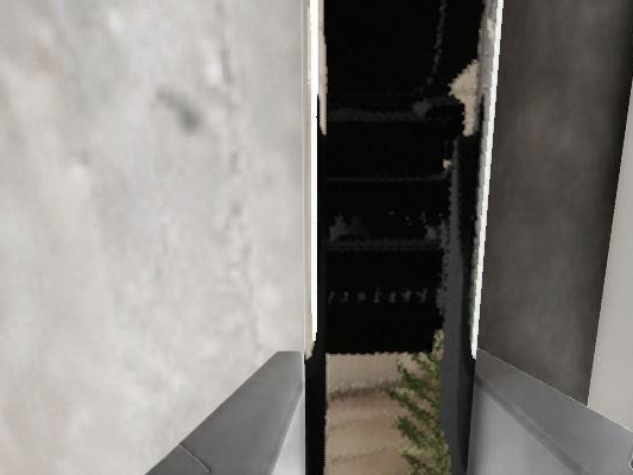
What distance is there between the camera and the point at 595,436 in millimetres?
75

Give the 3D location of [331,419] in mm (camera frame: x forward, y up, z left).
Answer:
(92, -23, -2)

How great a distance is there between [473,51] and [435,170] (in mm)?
13

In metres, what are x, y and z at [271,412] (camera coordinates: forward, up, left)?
(0.082, -0.020, 0.005)

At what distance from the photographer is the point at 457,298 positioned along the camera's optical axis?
0.09m

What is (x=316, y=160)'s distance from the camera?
81 mm

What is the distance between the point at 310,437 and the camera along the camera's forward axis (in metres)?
0.09

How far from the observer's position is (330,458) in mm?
94

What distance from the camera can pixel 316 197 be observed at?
0.271 ft

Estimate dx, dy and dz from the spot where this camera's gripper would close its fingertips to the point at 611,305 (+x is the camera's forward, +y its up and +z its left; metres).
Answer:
(0.009, 0.011, -0.041)

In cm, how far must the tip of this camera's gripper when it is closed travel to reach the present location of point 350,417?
1.8

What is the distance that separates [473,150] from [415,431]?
37mm

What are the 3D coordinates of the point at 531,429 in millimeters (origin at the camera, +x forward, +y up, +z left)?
(78, -21, -23)

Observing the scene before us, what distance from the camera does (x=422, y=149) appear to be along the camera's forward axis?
81 millimetres

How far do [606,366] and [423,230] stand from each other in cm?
5.6

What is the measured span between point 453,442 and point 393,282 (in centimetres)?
2.4

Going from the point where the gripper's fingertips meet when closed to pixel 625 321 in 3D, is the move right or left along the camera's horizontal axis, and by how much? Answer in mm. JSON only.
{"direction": "right", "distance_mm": 41}

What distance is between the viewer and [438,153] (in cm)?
8.1

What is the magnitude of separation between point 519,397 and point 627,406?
37mm

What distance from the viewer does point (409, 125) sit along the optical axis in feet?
0.26
